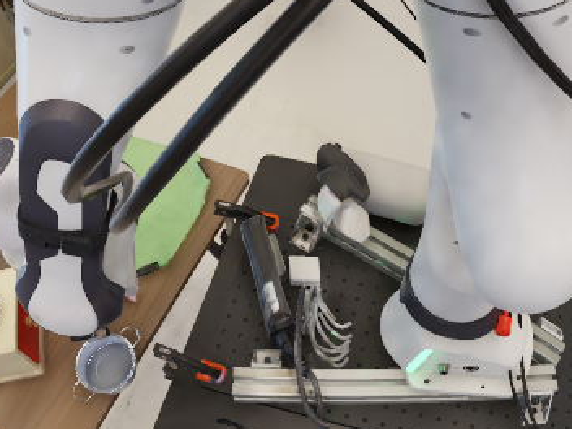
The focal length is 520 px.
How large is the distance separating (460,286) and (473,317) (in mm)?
70

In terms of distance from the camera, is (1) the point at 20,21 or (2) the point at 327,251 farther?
(2) the point at 327,251

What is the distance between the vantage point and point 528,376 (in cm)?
65.8

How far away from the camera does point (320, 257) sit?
81.2cm

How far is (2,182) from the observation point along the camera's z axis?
16.36 inches

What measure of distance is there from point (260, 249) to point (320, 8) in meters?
0.688

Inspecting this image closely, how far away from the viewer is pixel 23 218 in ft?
1.082

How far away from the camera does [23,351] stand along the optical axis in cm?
70.3

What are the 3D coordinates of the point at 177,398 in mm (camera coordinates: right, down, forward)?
(-152, 261, 694)

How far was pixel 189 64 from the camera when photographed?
8.2 centimetres

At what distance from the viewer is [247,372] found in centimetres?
66.3

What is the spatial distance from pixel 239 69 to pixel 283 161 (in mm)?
864

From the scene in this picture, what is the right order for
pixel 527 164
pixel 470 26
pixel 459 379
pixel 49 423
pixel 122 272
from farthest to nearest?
pixel 49 423, pixel 459 379, pixel 122 272, pixel 527 164, pixel 470 26

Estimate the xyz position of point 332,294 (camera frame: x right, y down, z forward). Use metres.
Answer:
(0.070, 0.120, 0.774)

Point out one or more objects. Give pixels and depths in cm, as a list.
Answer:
- silver pot [96, 366]: 75.7 cm
- enabling switch [265, 281]: 73.2 cm
- wooden box [23, 353]: 70.3 cm

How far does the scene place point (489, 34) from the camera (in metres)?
0.260

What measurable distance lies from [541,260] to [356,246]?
18.44 inches
